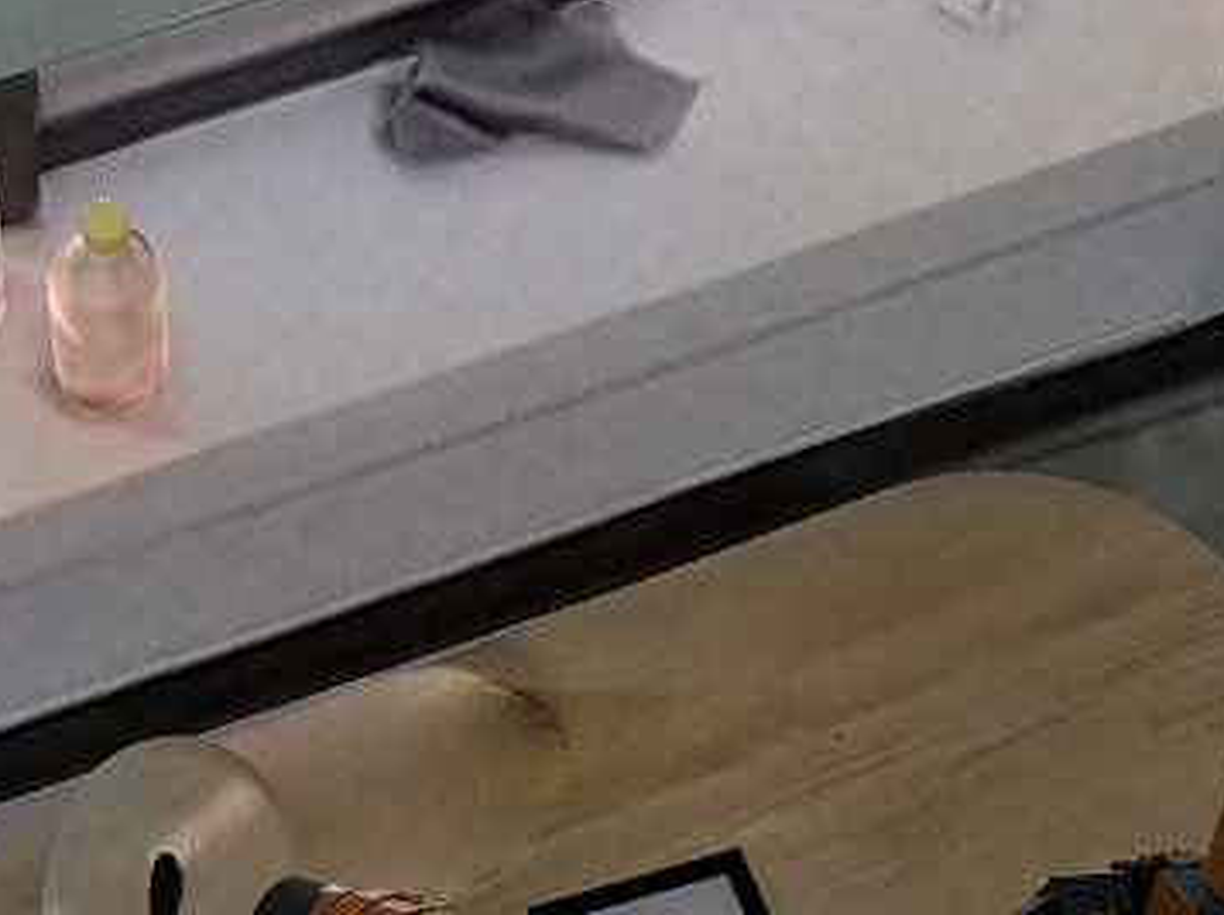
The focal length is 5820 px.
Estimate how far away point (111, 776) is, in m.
3.942
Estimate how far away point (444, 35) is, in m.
4.532
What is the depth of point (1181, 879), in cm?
363.9
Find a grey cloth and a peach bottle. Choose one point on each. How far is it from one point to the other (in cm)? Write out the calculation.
Grey cloth: pixel (550, 73), depth ≈ 451.8 cm
Peach bottle: pixel (97, 320), depth ≈ 423.3 cm
Offset in the image plane ≈ 38.8 cm
Depth offset = 451.8 − 423.3 = 28.5 cm
Straight-line distance = √(offset in the image plane² + depth offset²) = √(38.8² + 28.5²) = 48.1 cm
